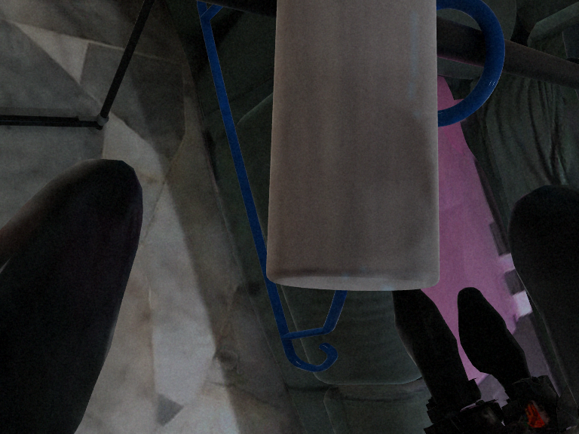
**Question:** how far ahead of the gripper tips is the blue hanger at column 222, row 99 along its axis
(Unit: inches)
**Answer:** 10 inches

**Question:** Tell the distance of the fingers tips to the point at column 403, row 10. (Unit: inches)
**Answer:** 2 inches

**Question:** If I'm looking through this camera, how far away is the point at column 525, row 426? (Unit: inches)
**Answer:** 11 inches

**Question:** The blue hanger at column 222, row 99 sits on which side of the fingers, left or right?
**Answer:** Left

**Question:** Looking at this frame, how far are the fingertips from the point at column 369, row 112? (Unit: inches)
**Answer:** 1 inch

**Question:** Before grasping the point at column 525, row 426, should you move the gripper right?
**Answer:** Yes

